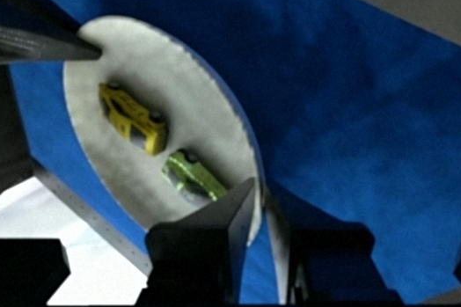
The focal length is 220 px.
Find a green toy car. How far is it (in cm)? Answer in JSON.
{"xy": [190, 184], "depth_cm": 16.2}
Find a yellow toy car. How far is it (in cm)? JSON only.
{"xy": [142, 128], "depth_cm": 16.3}
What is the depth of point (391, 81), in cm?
10.7
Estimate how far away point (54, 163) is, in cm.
32.8
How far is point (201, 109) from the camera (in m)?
0.152
